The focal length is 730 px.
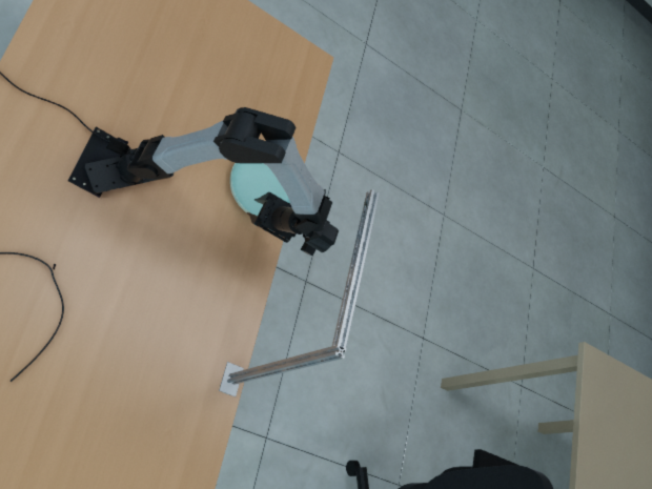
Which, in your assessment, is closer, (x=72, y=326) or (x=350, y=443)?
(x=72, y=326)

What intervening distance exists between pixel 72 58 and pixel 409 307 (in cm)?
178.1

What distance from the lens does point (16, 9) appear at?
240.0 cm

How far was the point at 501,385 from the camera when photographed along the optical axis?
3.213m

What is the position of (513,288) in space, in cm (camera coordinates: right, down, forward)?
(88.5, 20.8, 343.0)

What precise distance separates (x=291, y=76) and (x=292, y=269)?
2.999 ft

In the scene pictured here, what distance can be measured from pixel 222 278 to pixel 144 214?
0.234 meters

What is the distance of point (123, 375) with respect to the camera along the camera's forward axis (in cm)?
154.2

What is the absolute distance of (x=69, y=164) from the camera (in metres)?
1.598

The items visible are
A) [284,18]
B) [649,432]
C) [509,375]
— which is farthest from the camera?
[284,18]

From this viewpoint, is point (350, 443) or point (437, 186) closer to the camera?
point (350, 443)

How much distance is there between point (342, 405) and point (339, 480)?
0.265 meters

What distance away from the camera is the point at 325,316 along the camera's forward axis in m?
2.776

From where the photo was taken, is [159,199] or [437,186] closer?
[159,199]

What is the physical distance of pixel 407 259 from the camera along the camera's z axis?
3.094m

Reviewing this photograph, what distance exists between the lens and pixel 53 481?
1.412 meters

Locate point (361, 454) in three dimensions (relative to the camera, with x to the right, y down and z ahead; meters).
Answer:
(0.131, 0.779, 2.701)

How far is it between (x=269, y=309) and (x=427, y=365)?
76.3 cm

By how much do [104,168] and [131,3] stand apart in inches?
17.87

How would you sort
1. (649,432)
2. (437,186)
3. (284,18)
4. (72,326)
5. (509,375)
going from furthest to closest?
1. (437,186)
2. (284,18)
3. (509,375)
4. (649,432)
5. (72,326)

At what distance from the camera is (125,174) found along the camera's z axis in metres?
1.622

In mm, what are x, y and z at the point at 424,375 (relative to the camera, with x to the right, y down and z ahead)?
(402, 537, 2976)

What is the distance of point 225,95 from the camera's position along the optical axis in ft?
6.171
